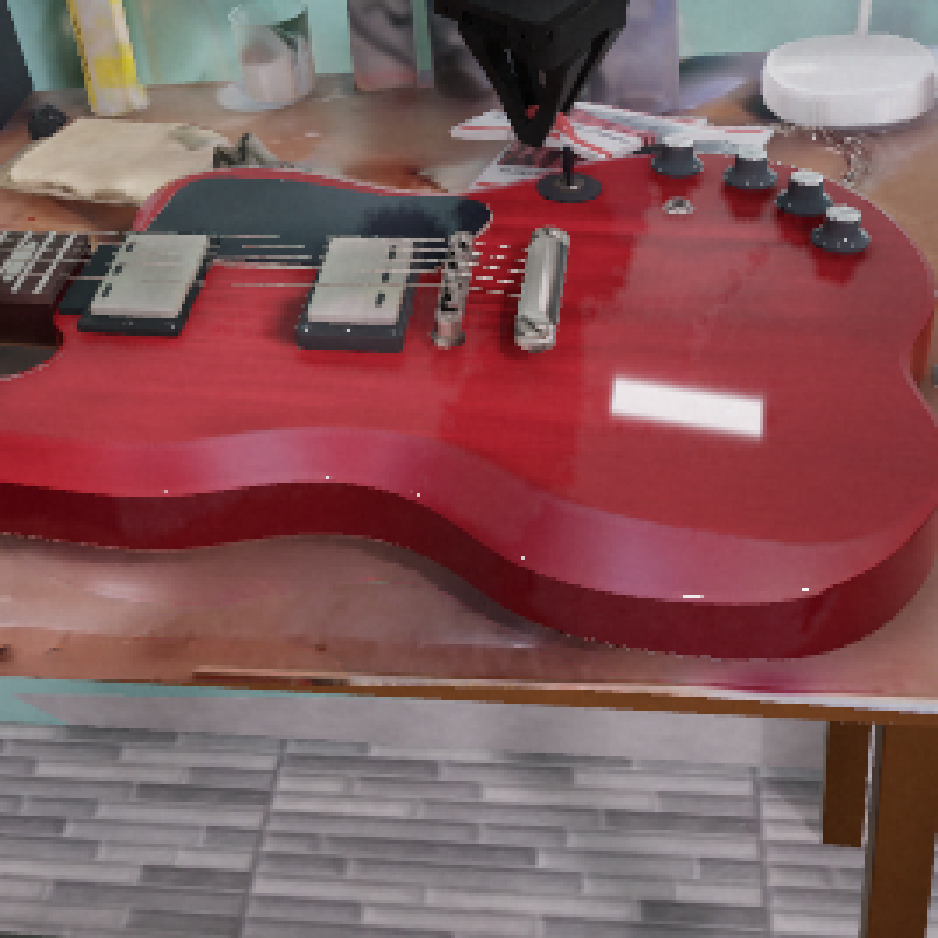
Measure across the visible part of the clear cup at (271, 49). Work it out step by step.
True span ~ 4.6 cm
Edges: (238, 54), (310, 44)
Span in the image = sqrt((310 - 238)**2 + (54 - 44)**2) = 73 px
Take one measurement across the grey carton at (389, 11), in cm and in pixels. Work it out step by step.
True span ~ 4.3 cm
Edges: (346, 15), (415, 10)
Span in the image = sqrt((415 - 346)**2 + (15 - 10)**2) = 69 px
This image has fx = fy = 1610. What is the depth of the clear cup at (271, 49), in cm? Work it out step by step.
Depth = focal length * true span / span in the image = 1610 * 4.6 / 73 = 101.5 cm
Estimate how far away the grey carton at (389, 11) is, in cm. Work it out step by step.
Depth = focal length * true span / span in the image = 1610 * 4.3 / 69 = 100.3 cm
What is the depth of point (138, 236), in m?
0.735
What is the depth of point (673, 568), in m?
0.535
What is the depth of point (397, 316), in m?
0.657
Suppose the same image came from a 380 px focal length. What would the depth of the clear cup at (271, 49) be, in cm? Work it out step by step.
Depth = focal length * true span / span in the image = 380 * 4.6 / 73 = 23.9 cm
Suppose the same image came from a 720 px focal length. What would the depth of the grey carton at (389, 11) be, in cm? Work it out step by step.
Depth = focal length * true span / span in the image = 720 * 4.3 / 69 = 44.9 cm
